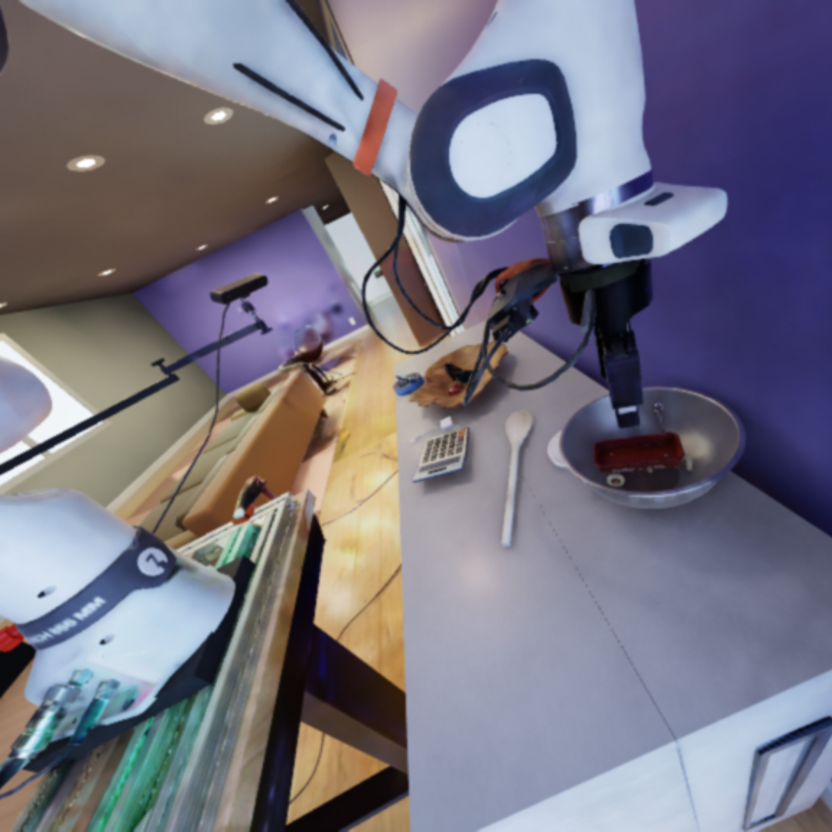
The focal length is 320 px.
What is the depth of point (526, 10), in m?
0.19
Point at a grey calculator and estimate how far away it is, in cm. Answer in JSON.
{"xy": [431, 462], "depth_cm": 62.6}
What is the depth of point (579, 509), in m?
0.43
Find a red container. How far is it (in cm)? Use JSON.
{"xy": [669, 448], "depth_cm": 41.7}
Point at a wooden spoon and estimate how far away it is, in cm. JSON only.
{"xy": [520, 422], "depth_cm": 63.7}
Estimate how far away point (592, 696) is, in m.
0.28
